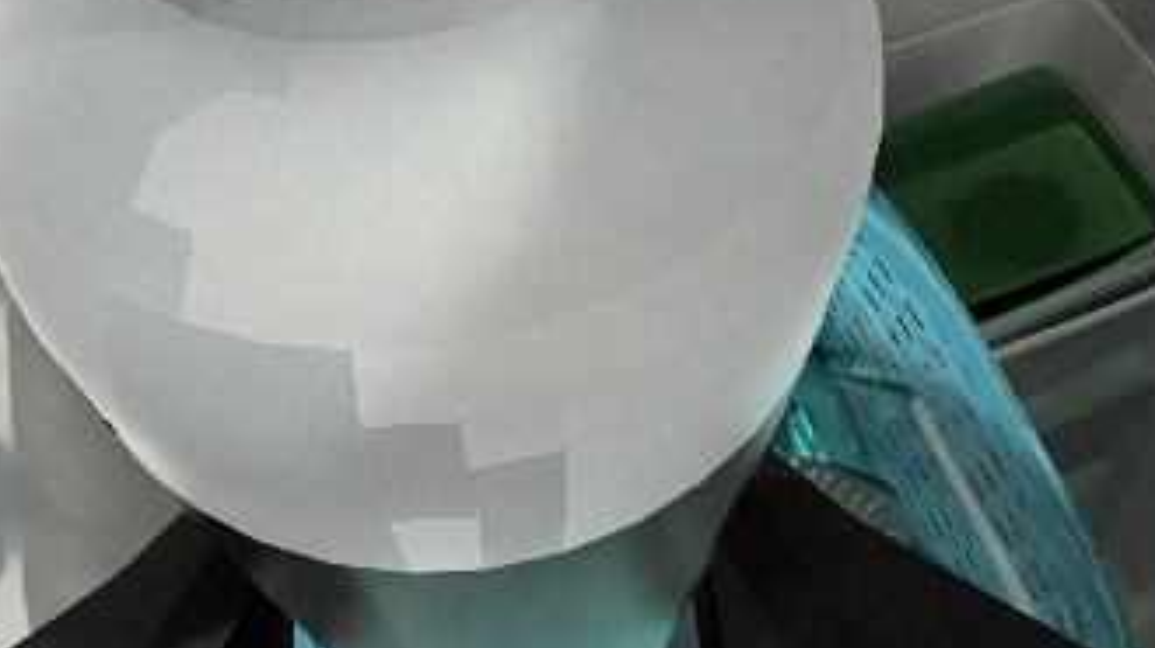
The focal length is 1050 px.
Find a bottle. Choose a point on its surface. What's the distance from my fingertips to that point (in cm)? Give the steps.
Where the fingertips would meet: pixel (483, 460), depth ≈ 11.6 cm
Bottle: pixel (561, 183), depth ≈ 3.8 cm
Forward = object depth - fingertip depth = 3.8 - 11.6 = -7.8 cm
Right of the fingertips ≈ 0.2 cm
Down from the fingertips ≈ -3.2 cm
Straight-line distance = √(forward² + right² + down²) = √((-7.8)² + 0.2² + (-3.2)²) = 8.4 cm
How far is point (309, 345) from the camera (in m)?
0.038
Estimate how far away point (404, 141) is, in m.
0.038
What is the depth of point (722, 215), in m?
0.040
